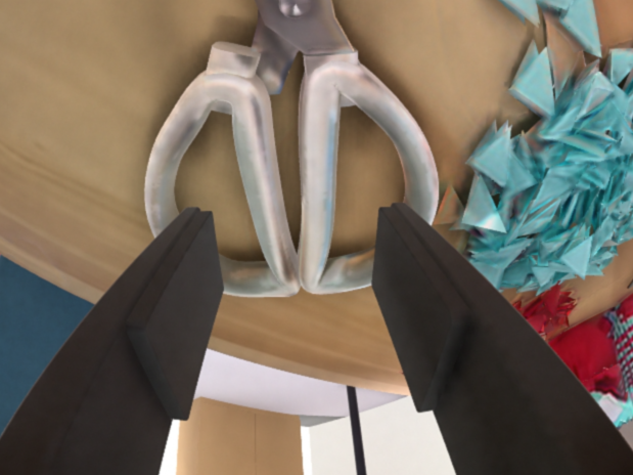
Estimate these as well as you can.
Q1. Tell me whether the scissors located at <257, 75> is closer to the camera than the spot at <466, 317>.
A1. no

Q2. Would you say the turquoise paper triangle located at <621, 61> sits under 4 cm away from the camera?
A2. no

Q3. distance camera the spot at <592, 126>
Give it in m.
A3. approx. 0.072 m

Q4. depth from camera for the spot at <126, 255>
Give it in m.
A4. approx. 0.117 m

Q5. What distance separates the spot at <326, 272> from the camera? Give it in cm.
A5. approx. 11.8 cm

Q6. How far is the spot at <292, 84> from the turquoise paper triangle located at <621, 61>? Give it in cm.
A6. approx. 11.7 cm

